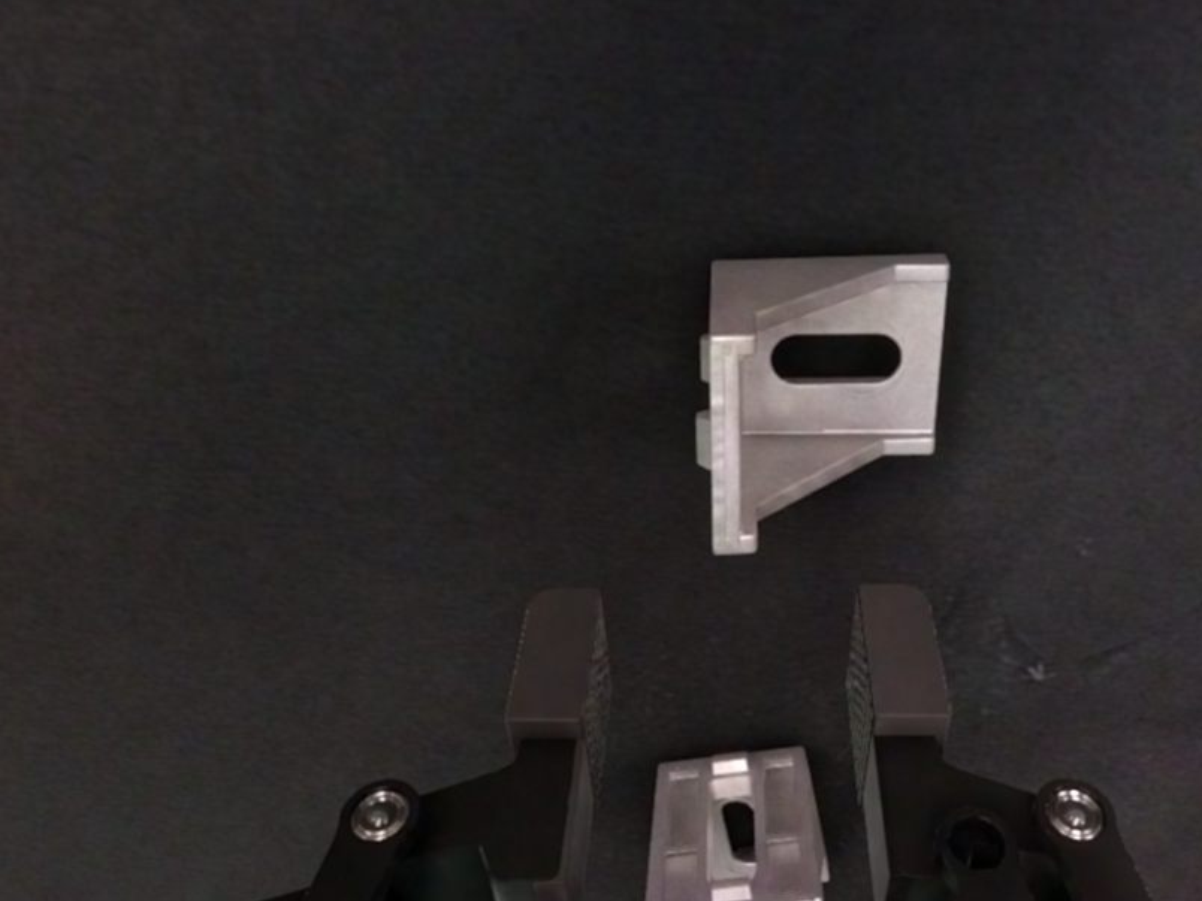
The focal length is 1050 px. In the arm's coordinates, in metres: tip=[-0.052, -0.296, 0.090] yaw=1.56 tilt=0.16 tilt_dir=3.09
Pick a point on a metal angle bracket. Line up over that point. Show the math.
Metal angle bracket: pixel (818, 438)
Where the gripper would land: (727, 499)
Gap right in the image ≈ 0.016 m
Gap up in the image ≈ -0.008 m (as if seen from straight overhead; perspective puts the point's pixel above the landing spot)
Image right, in the arm's axes = (cos(yaw), sin(yaw)) = (cos(1.56), sin(1.56)) = (0.011, 1.000)
Image up, in the arm's axes = (-sin(yaw), cos(yaw)) = (-1.000, 0.011)
Move = gap right × image right + gap up × image up = 0.016 × (0.011, 1.000) + (-0.008) × (-1.000, 0.011) = (0.008, 0.016) m
New position = tip + move = (-0.052, -0.296) + (0.008, 0.016) = (-0.044, -0.280) m
Length of the move = √(0.008² + 0.016²) = 0.018 m
Lined up already (within 0.02 m)? 0.018 < 0.02, so yes
